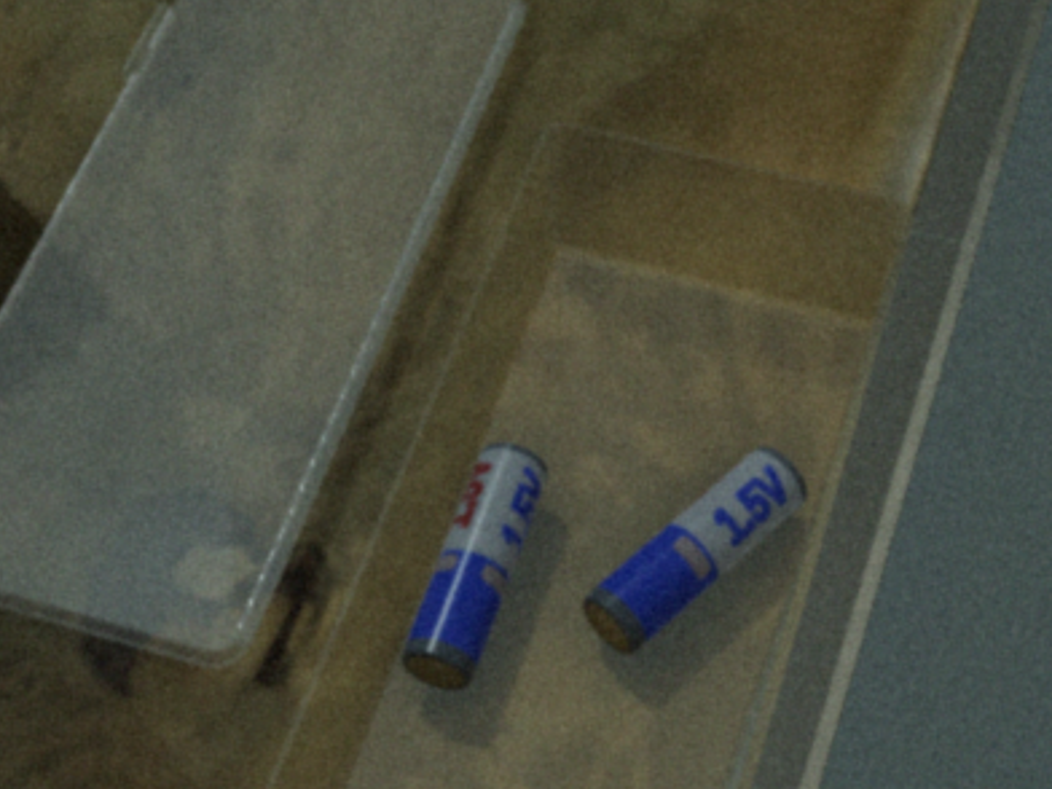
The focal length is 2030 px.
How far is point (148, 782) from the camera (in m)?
0.379
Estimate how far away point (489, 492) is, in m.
0.390
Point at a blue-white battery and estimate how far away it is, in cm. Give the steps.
Pixel: (682, 575)
Edges: (598, 635), (791, 463)
Span in the image = √((791 − 598)² + (635 − 463)²) = 259 px
Actual span ≈ 5.0 cm
Depth = focal length × actual span / span in the image = 2030 × 5.0 / 259 = 39.2 cm
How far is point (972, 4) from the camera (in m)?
0.476
